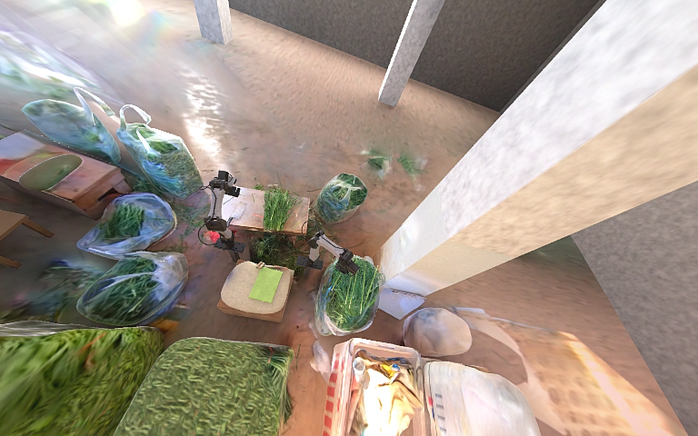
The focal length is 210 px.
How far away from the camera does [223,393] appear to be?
1155mm

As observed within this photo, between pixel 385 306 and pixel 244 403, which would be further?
pixel 385 306

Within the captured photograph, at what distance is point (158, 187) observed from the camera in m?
1.957

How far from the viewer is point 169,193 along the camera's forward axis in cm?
196.7

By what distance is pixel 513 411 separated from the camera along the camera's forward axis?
1019 millimetres

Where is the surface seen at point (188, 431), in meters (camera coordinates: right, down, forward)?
(-0.802, 1.071, 1.049)

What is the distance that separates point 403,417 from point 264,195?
5.978 feet

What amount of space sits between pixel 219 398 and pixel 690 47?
6.757 ft

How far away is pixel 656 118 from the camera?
0.499m

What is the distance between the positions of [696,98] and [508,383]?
1.298m

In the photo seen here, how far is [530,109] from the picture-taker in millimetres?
760

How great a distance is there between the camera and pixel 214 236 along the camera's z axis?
1704 mm

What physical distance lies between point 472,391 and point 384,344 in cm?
49.2

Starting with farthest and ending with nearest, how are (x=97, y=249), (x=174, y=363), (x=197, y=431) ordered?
1. (x=97, y=249)
2. (x=174, y=363)
3. (x=197, y=431)

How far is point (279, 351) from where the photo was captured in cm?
134.8

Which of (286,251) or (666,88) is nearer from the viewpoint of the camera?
(666,88)

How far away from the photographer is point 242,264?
156.7 cm

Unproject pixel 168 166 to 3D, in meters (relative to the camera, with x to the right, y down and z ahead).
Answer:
(-1.479, -0.421, 1.719)

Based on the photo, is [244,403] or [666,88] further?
[244,403]

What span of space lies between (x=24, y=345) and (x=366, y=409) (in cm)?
170.0

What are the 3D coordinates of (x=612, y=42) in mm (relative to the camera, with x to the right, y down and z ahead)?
(709, -474, 565)

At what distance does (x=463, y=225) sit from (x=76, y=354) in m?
2.034

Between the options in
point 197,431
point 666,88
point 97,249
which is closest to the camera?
point 666,88
